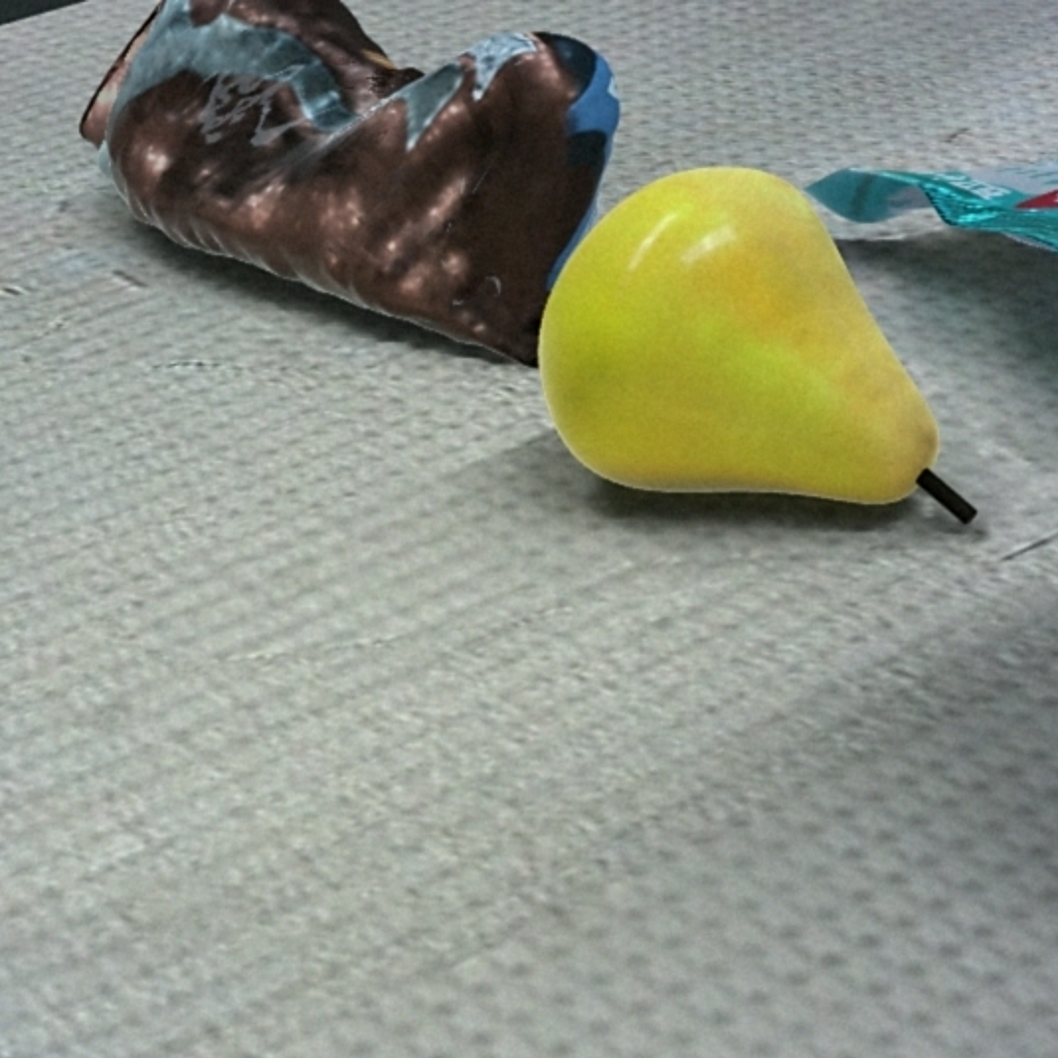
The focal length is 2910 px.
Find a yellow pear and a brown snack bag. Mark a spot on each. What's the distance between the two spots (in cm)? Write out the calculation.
Yellow pear: pixel (734, 390), depth ≈ 62.2 cm
Brown snack bag: pixel (501, 212), depth ≈ 74.6 cm
Difference across the image ≈ 7.5 cm
Depth difference = 74.6 - 62.2 = 12.4 cm
Distance = √(difference across the image² + depth difference²) = √(7.5² + 12.4²) = 14.5 cm
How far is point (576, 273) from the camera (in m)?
0.635
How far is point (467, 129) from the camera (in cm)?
74.5
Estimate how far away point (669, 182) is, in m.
0.636
